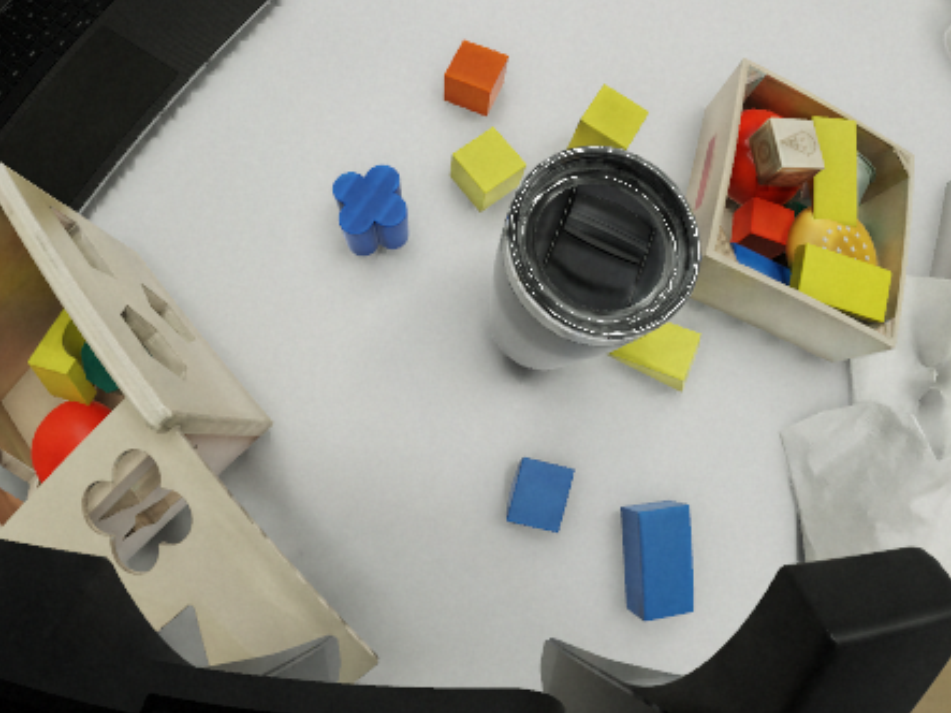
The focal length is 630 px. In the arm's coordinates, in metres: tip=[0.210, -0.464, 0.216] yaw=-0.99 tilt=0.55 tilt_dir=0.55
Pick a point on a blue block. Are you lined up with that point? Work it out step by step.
Blue block: at (647, 559)
Going straight down, the gripper lands at: (437, 540)
Error right in the image ≈ 0.109 m
Error up in the image ≈ -0.008 m
Image right, in the arm's axes = (cos(yaw), sin(yaw)) = (cos(-0.99), sin(-0.99)) = (0.549, -0.836)
Image up, in the arm's axes = (-sin(yaw), cos(yaw)) = (0.836, 0.549)
Move = error right × image right + error up × image up = 0.109 × (0.549, -0.836) + (-0.008) × (0.836, 0.549) = (0.053, -0.096) m
New position = tip + move = (0.210, -0.464) + (0.053, -0.096) = (0.263, -0.560) m
Length of the move = √(0.053² + (-0.096)²) = 0.110 m
Lined up (within 0.02 m)? 0.110 ≥ 0.02, so no
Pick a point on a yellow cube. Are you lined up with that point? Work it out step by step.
Yellow cube: at (486, 157)
Going straight down, the gripper lands at: (437, 540)
Error right in the image ≈ 0.025 m
Error up in the image ≈ 0.206 m
Image right, in the arm's axes = (cos(yaw), sin(yaw)) = (cos(-0.99), sin(-0.99)) = (0.549, -0.836)
Image up, in the arm's axes = (-sin(yaw), cos(yaw)) = (0.836, 0.549)
Move = error right × image right + error up × image up = 0.025 × (0.549, -0.836) + 0.206 × (0.836, 0.549) = (0.186, 0.092) m
New position = tip + move = (0.210, -0.464) + (0.186, 0.092) = (0.396, -0.372) m
Length of the move = √(0.186² + 0.092²) = 0.208 m
Lined up (within 0.02 m)? 0.208 ≥ 0.02, so no
